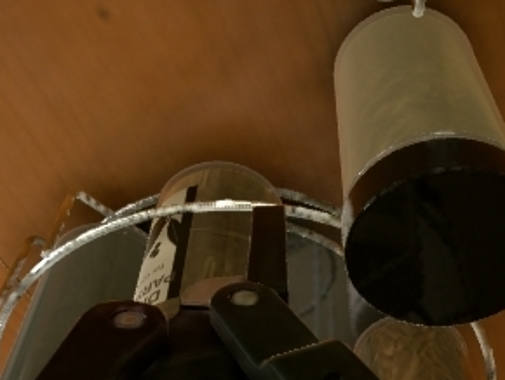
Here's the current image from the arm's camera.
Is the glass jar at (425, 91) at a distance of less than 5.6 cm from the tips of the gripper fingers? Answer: Yes.
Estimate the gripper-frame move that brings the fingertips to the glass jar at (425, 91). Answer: 0.3 cm to the right, 3.1 cm up, 1.8 cm forward.
